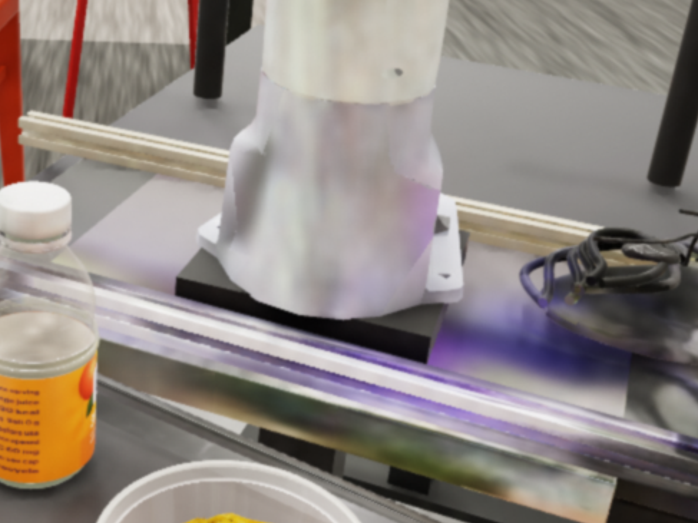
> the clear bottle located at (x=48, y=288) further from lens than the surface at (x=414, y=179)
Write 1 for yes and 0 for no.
0
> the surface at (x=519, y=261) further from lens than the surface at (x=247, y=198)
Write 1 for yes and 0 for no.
1
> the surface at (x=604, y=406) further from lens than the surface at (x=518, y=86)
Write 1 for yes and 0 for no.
0
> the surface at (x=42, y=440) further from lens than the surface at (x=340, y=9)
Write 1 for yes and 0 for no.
0
